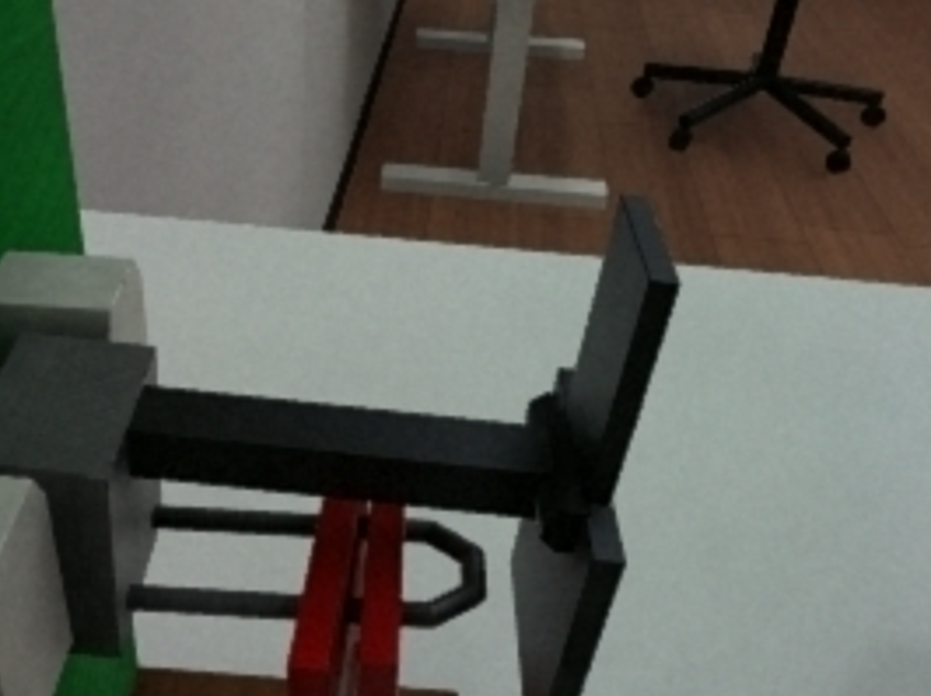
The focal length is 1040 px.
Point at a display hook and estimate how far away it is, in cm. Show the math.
Pixel: (103, 435)
Opposite edges: (14, 343), (615, 486)
Apparent span = √((615 - 14)² + (486 - 343)²) = 618 px
Physical span ≈ 8.1 cm
Depth = focal length × physical span / apparent span = 1040 × 8.1 / 618 = 13.6 cm
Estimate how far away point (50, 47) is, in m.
0.17
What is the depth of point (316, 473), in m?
0.13
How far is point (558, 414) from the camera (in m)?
0.14
